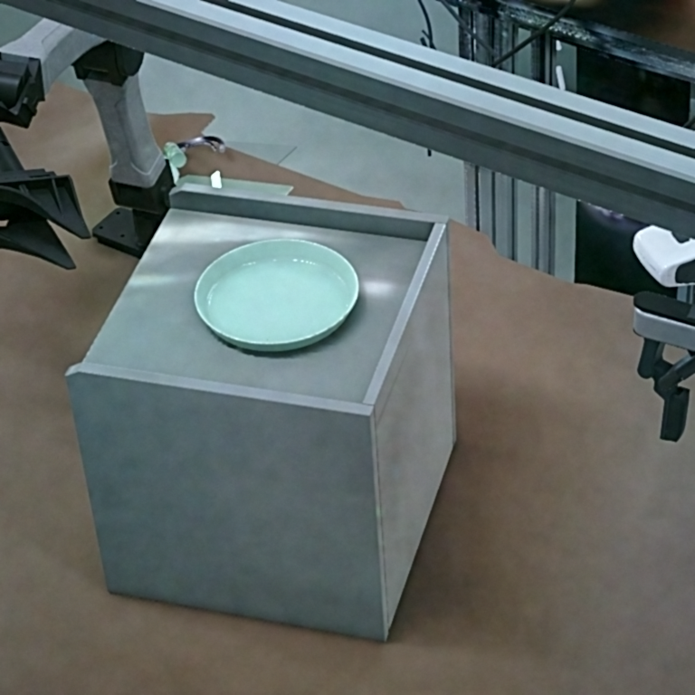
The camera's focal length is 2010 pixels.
Operator: i need the depth for the mint green plate near 299,293
Robot: Roughly 7.5 ft
Operator: Check whether the distance from the camera to point 147,309 exceeds 6 ft.
Robot: Yes
Operator: Checking: how far is point 608,526 from my camera right now?
Robot: Roughly 8.0 ft
Operator: How much is the distance from the mint green plate near 299,293 to point 608,526?
Robot: Roughly 1.6 ft
Operator: Please report the distance between the lens and point 387,349.
Robot: Roughly 7.1 ft
Operator: point 236,671 further than 20 ft from cam
Robot: No
Operator: Measure how far point 236,671 and point 387,349 are from each other.
Robot: Roughly 1.4 ft
